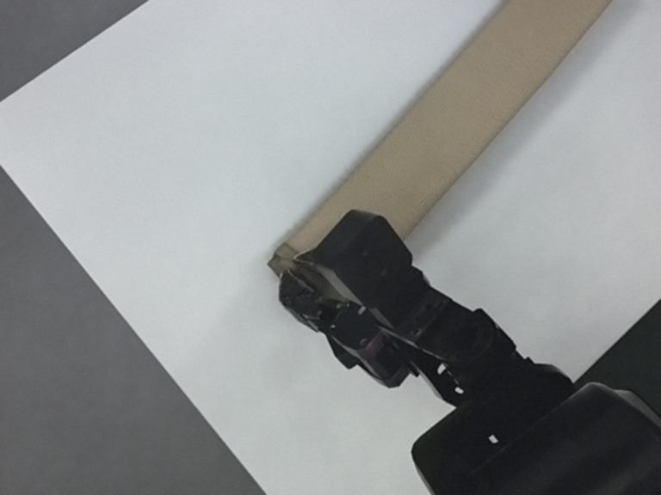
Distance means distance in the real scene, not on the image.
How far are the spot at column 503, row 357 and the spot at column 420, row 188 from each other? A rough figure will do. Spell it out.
Thirty-one centimetres
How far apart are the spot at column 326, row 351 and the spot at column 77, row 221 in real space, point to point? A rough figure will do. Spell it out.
Twenty-eight centimetres
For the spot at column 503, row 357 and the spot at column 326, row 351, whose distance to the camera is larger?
The spot at column 326, row 351
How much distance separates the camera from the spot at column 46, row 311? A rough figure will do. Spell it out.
One hundred fifty centimetres
